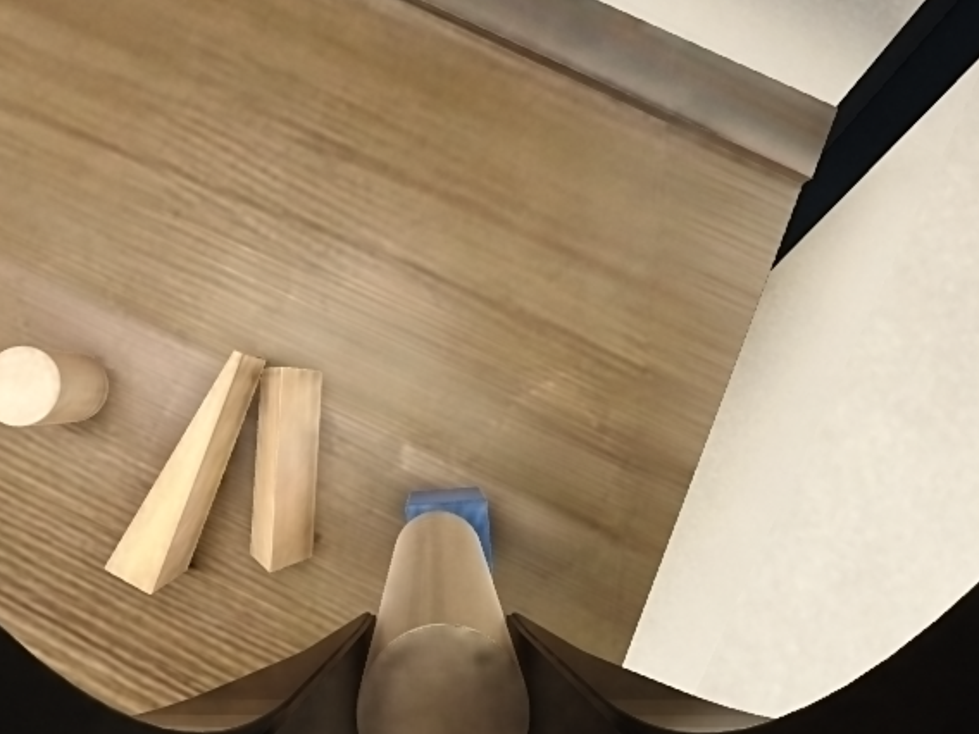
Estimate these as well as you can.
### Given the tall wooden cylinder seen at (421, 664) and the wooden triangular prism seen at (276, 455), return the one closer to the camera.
The tall wooden cylinder.

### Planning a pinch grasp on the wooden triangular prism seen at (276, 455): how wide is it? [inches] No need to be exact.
1 inch.

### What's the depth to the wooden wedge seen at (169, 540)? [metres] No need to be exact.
0.19 metres.

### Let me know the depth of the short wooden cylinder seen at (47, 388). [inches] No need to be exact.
8 inches.

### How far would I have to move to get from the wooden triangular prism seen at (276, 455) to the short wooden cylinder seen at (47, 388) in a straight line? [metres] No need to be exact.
0.08 metres.

